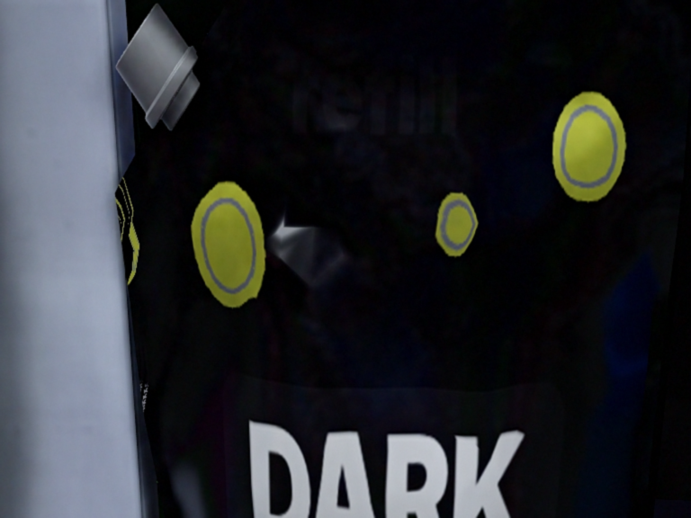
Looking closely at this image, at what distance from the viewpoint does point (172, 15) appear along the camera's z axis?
2.480 feet

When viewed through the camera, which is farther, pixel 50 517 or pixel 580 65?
pixel 50 517

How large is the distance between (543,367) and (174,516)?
8.2 cm

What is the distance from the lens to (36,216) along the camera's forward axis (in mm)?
475

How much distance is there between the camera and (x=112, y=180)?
1.544ft

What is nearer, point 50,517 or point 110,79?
point 110,79

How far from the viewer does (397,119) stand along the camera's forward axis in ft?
1.474

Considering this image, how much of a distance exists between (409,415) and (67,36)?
0.093 m

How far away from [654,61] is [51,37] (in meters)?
0.109

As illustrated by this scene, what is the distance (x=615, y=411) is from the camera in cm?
46.2

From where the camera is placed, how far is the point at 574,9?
44.0 centimetres

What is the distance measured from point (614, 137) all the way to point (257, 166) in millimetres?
64

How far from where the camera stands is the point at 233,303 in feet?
1.507

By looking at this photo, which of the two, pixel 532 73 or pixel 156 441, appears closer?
pixel 532 73

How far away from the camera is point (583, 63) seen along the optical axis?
44.3 centimetres

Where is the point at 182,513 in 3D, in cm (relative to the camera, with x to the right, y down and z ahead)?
(-3.1, 4.8, 48.5)

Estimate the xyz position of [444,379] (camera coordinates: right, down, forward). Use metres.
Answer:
(0.017, 0.021, 0.452)

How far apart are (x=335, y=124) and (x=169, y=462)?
0.250ft

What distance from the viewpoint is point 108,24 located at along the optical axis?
46.2cm

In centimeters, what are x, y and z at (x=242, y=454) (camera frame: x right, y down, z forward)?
(-1.9, 3.5, 46.2)
